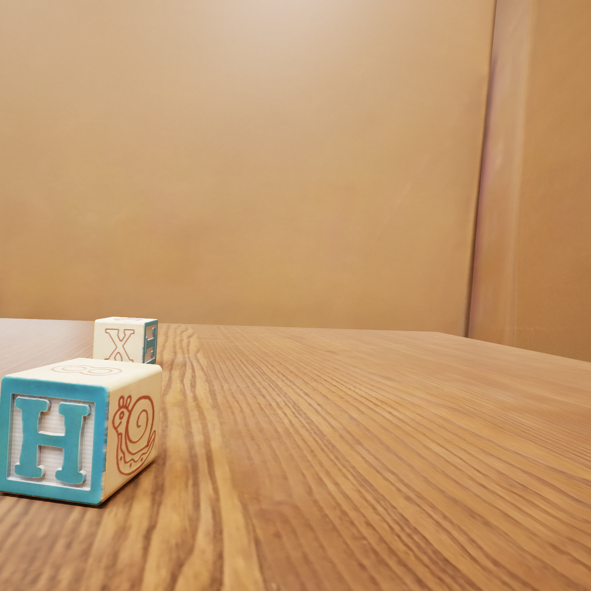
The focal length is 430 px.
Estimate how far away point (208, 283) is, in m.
0.580
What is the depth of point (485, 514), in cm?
11.4
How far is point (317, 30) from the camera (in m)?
0.606
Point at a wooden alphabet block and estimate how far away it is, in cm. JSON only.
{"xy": [114, 415], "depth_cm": 10.9}
